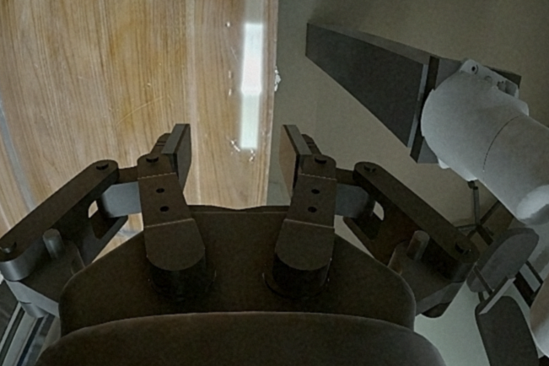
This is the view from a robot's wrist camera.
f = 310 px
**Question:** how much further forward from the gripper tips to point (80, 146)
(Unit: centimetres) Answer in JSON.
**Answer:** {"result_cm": 28.1}

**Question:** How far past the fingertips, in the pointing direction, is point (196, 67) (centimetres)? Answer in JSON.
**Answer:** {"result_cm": 27.5}

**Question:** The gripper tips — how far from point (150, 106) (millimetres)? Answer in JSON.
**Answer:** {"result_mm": 310}

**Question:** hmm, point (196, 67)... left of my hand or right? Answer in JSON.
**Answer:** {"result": "left"}

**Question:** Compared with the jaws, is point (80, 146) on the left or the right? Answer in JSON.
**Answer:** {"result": "left"}

